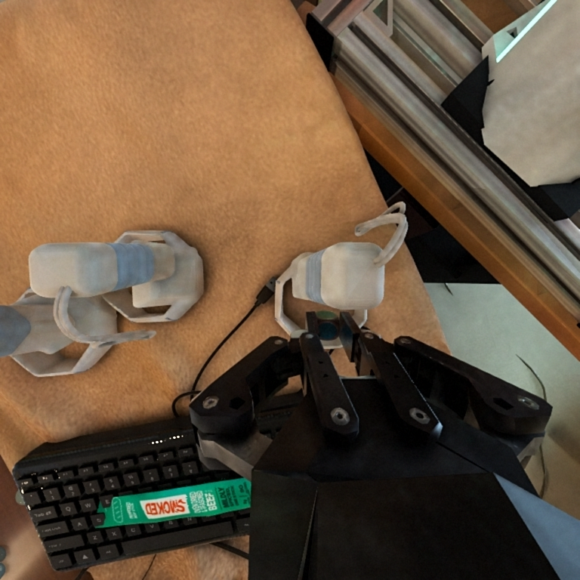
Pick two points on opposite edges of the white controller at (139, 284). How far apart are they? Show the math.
Physical size ≈ 11.3 cm
Endpoints: (55, 298), (203, 275)
Size in pixels = √((203 − 55)² + (298 − 275)²) = 150 px
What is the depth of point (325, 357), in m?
0.10
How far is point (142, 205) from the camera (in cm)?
21.8
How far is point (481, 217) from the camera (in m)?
0.25
